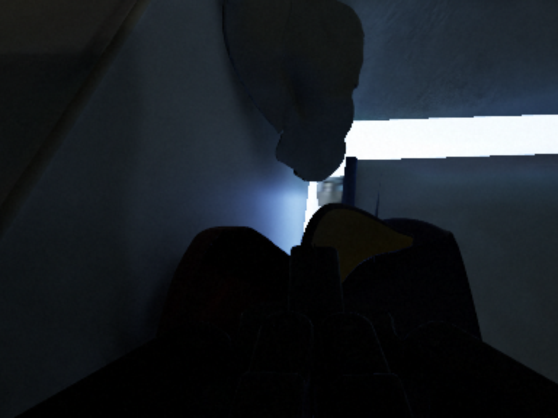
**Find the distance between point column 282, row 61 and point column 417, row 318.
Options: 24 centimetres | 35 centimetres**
24 centimetres

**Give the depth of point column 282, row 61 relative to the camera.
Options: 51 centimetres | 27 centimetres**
51 centimetres

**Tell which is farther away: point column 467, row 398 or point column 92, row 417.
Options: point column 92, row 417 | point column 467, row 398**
point column 467, row 398

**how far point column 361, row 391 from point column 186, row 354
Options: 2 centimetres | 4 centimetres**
4 centimetres

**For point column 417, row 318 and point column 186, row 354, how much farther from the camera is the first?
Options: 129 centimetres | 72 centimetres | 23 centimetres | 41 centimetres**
23 centimetres

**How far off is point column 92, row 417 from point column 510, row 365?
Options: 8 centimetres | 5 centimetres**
8 centimetres

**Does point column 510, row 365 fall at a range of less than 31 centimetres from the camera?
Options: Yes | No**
Yes

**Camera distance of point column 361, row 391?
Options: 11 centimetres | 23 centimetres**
11 centimetres

